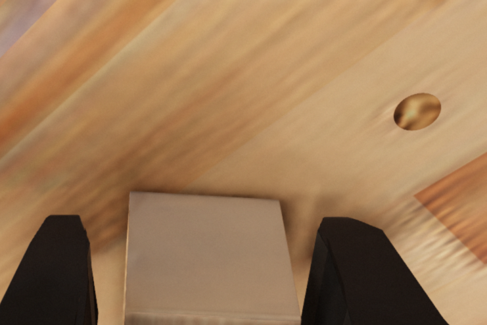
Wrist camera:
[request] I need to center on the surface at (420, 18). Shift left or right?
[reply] right
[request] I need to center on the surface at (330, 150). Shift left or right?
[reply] right
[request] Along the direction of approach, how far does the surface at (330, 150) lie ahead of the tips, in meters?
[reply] around 0.009 m
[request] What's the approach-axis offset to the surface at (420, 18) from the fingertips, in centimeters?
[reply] around 0.7 cm
